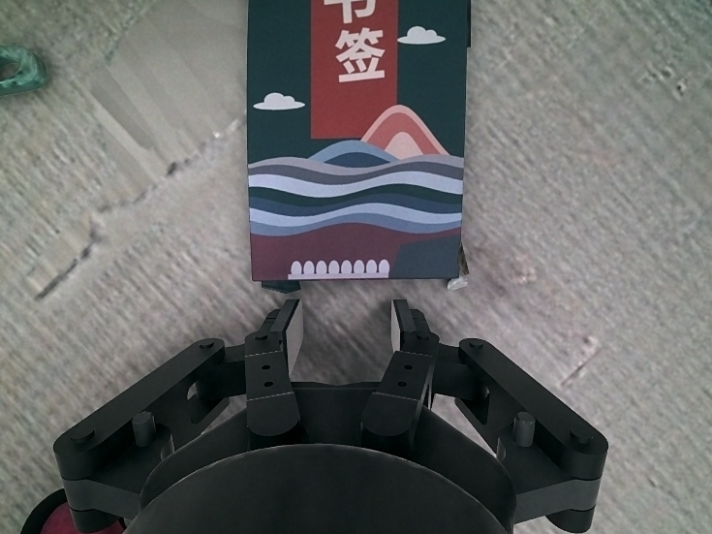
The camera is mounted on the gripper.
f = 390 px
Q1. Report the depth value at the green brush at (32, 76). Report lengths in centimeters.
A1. I'd estimate 18.4cm.

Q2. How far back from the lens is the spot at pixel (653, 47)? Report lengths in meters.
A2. That's 0.186m.

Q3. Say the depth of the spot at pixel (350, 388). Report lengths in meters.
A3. Its depth is about 0.118m.

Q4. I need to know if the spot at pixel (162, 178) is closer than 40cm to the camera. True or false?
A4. true

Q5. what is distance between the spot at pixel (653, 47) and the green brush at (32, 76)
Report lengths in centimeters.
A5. approx 29.6cm

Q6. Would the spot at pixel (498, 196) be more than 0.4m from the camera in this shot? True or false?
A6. false

